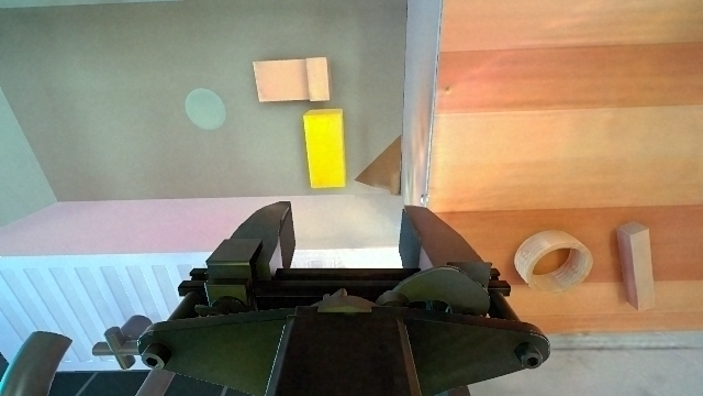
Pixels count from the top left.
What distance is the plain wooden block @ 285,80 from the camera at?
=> about 220 mm
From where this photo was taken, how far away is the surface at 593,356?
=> about 204 mm
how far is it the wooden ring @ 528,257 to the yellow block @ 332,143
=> about 156 mm
